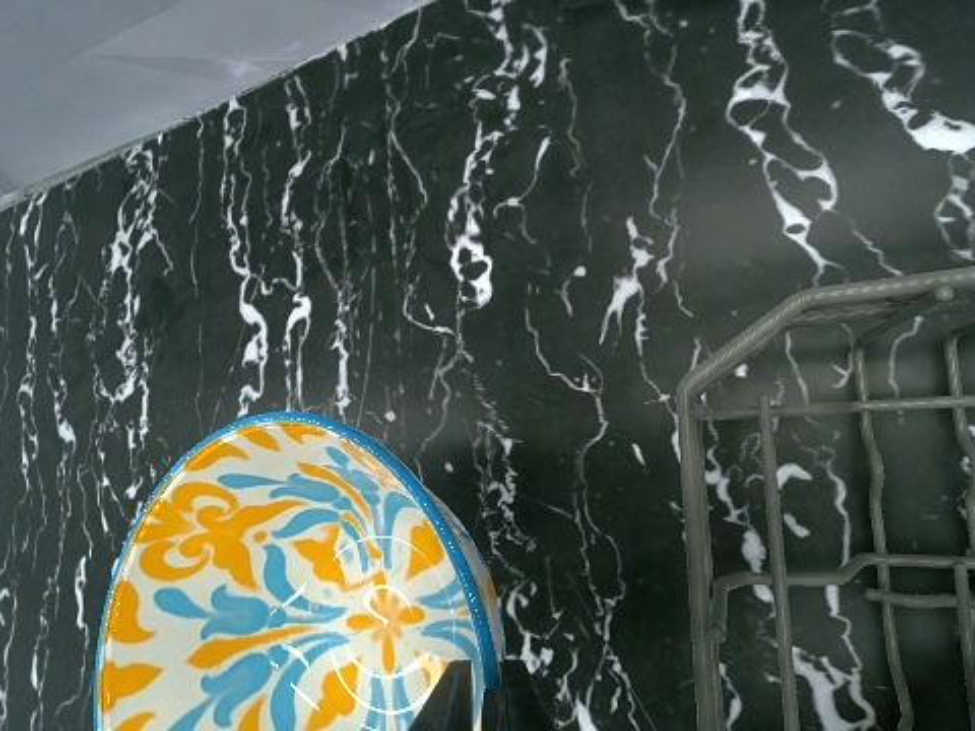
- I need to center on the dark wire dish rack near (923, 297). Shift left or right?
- Right
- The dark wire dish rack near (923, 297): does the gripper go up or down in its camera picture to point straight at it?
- Up
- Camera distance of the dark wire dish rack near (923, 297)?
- 13.1 cm
